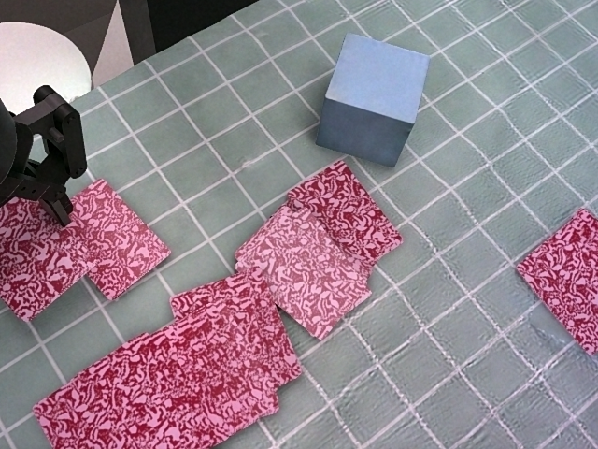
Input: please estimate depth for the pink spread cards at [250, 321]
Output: 453mm
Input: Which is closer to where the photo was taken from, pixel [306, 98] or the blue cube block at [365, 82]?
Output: the blue cube block at [365, 82]
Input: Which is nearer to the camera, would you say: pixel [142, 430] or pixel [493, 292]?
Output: pixel [142, 430]
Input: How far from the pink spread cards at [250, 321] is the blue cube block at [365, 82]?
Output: 201mm
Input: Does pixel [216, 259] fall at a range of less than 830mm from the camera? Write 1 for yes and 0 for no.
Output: 1
